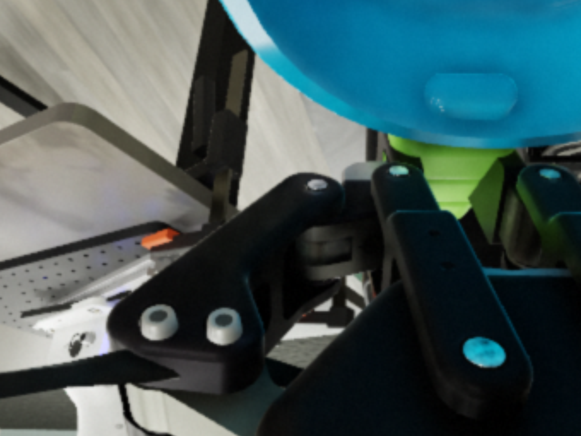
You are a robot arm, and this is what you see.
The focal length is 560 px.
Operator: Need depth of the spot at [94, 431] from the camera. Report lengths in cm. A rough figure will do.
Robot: 61
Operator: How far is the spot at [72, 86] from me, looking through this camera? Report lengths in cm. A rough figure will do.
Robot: 161
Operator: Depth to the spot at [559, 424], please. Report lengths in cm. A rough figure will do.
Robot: 7
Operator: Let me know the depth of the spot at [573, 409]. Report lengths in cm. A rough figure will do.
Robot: 7
